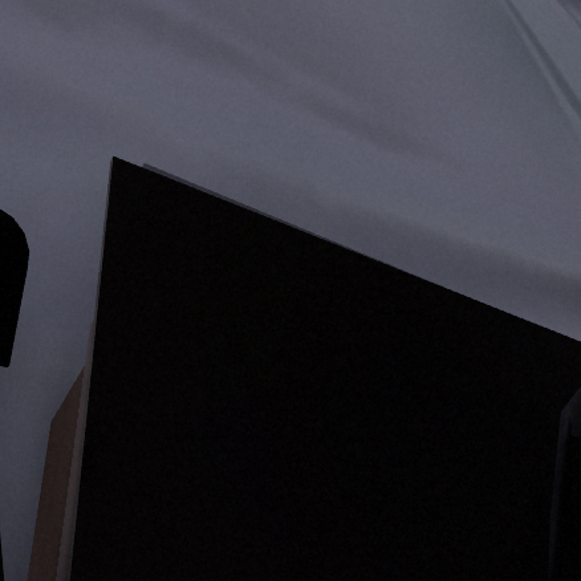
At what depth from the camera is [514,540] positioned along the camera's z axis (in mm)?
116

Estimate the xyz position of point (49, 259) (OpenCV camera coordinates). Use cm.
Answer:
(-5.2, -0.7, 15.0)

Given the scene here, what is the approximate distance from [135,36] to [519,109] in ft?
0.881

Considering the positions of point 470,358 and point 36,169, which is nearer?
point 470,358

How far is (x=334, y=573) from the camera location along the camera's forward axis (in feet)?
0.302

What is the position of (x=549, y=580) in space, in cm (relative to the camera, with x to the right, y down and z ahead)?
(3.0, 3.3, 7.8)

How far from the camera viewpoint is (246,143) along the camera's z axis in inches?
8.79

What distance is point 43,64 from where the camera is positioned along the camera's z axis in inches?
7.51

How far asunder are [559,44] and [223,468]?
0.613 metres

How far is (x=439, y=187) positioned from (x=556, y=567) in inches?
8.77

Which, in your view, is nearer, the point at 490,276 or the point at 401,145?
the point at 490,276

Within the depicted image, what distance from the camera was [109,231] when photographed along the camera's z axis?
0.356ft

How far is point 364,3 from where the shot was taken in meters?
0.377

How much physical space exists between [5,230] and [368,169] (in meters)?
0.199

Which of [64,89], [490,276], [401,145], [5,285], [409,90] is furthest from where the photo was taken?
[409,90]

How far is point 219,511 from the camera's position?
8.8cm

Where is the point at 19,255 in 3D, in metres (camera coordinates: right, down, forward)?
(-0.030, -0.004, 0.076)

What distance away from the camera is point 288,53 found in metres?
0.284

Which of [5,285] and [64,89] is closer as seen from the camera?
[5,285]

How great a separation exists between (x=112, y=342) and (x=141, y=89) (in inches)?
5.27

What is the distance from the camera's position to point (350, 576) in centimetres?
9.3

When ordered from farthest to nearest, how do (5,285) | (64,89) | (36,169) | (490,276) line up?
1. (490,276)
2. (64,89)
3. (36,169)
4. (5,285)
